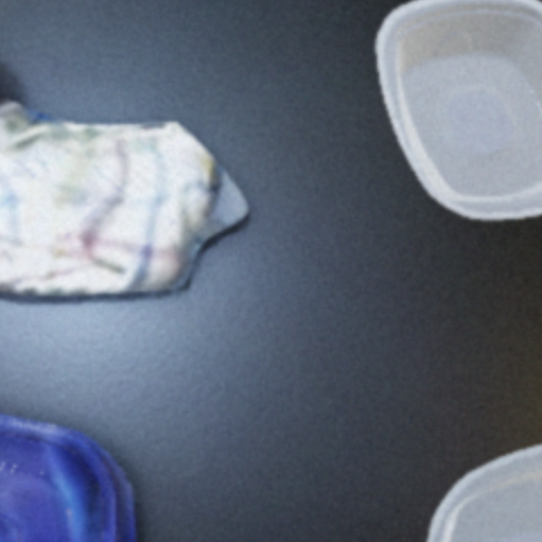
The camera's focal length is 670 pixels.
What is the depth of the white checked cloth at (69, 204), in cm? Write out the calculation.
Physical size ≈ 12.5 cm
Edges: (56, 295), (82, 124)
Size in pixels = √((82 - 56)² + (295 - 124)²) = 173 px
Distance = focal length · physical size / size in pixels = 670 · 12.5 / 173 = 48.4 cm
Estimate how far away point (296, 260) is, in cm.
46.5
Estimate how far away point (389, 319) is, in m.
0.450
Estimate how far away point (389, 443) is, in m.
0.423
